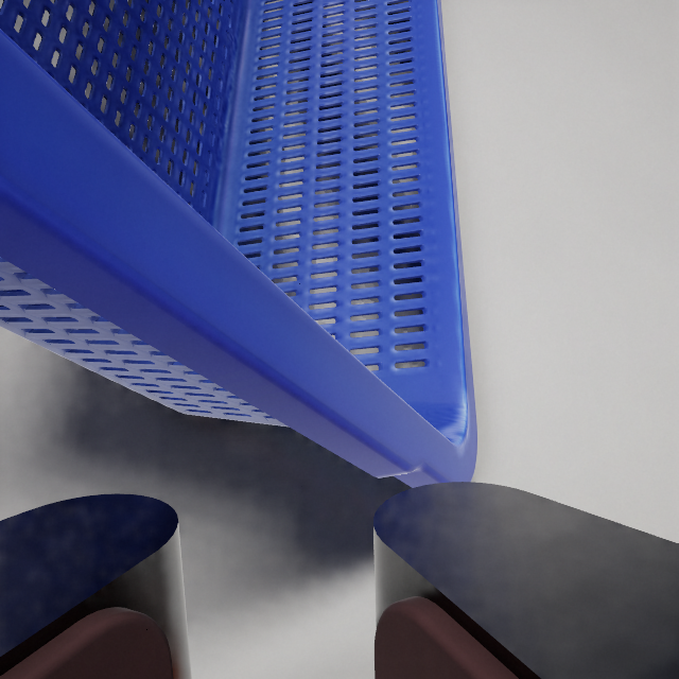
In camera coordinates, pixel <365, 4> has a depth of 33 cm.
The depth at pixel <650, 420> is 23 cm.
As the crow flies, the blue plastic basket at <158, 288> to pixel <439, 10> is 30 cm.
The picture puts pixel <37, 563> at a depth of 6 cm.
Between the blue plastic basket at <158, 288> and pixel <258, 386>, the one lying at greater depth is pixel <258, 386>.
The range from the camera to pixel <599, 230> is 27 cm.
